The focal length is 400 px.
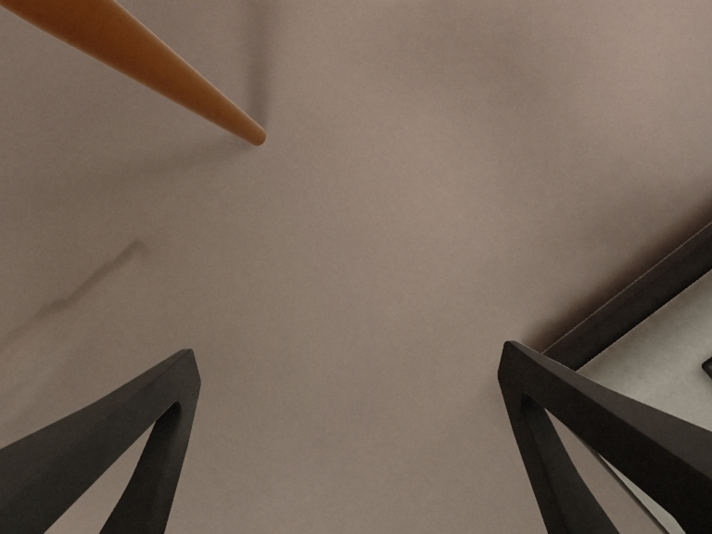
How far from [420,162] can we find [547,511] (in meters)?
0.569

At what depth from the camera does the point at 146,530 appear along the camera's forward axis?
0.086 metres

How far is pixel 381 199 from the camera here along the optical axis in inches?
24.72

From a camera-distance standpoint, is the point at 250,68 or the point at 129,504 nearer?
the point at 129,504

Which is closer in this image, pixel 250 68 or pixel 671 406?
pixel 671 406

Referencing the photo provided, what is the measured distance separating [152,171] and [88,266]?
0.674 feet

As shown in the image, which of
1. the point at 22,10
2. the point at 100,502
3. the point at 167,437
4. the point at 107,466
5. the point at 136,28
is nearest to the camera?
the point at 107,466

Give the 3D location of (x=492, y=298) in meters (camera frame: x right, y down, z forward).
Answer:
(0.213, 0.050, 0.632)

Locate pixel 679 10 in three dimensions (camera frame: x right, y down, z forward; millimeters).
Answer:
(450, -359, 572)

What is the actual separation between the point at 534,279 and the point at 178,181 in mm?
595

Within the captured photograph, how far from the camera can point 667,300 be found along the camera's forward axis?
50.8 cm

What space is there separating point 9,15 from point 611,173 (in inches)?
39.33

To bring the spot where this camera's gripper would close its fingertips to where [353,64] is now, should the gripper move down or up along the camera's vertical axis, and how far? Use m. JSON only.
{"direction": "up", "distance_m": 0.340}

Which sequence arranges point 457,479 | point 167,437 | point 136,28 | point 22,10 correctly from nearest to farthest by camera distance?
point 167,437
point 22,10
point 136,28
point 457,479

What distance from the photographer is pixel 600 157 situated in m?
0.599

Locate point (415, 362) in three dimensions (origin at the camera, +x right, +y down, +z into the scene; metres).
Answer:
(0.096, 0.157, 0.651)

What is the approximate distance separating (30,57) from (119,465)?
73.2cm

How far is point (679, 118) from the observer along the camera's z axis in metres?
0.586

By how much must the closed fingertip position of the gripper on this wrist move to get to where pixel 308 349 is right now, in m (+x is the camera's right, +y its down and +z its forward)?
(-0.080, 0.110, 0.546)

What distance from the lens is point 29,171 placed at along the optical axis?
665 mm

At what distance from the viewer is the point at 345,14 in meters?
0.603

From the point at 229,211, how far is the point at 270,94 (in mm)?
199

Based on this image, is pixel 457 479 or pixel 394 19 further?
pixel 457 479

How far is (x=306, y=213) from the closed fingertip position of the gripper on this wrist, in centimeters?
54.0

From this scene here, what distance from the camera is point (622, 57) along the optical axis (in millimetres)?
583

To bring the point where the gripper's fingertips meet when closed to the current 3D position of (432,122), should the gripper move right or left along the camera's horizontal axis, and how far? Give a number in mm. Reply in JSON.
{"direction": "right", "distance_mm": 118}

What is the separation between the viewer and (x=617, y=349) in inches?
18.79
